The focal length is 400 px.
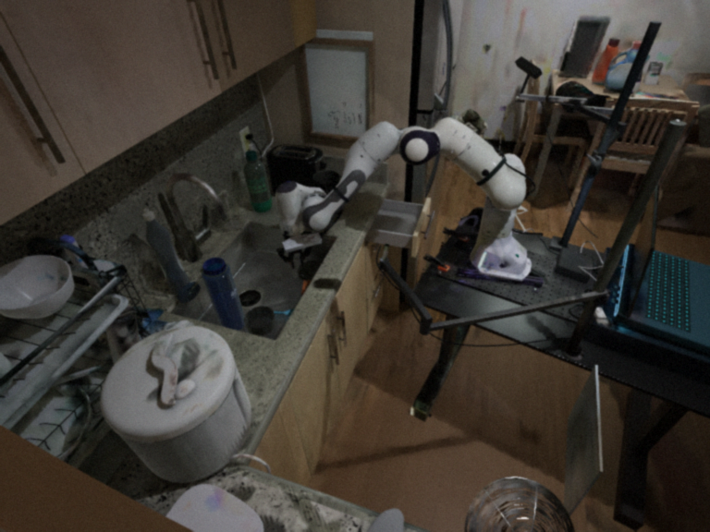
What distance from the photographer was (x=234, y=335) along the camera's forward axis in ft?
3.92

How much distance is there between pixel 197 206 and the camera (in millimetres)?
1516

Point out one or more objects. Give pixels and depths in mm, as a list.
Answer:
- small whiteboard (344, 105): 1664 mm
- white rice cooker (166, 383): 757 mm
- green bottle (259, 176): 1579 mm
- white bowl (48, 284): 906 mm
- round kitchenware (520, 482): 579 mm
- blue bottle (220, 300): 1290 mm

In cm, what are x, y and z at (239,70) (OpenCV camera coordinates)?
(-32.0, -54.4, 111.3)

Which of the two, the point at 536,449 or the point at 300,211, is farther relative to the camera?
the point at 536,449

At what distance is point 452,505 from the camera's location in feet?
5.25

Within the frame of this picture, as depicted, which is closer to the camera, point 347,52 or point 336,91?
point 347,52

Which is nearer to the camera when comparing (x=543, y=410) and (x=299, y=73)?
(x=299, y=73)

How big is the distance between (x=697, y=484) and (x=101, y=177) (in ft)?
8.00

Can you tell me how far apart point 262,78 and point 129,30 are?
1.01 m

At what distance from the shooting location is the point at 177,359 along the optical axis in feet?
2.70

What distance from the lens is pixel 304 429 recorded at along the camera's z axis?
1389mm

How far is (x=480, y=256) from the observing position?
145.8cm

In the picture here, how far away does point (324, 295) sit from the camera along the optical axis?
1309mm

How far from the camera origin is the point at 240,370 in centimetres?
110.0

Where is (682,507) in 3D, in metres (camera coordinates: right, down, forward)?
(1.282, 0.946, 1.566)

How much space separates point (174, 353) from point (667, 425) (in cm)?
172.8

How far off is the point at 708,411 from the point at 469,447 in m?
0.92
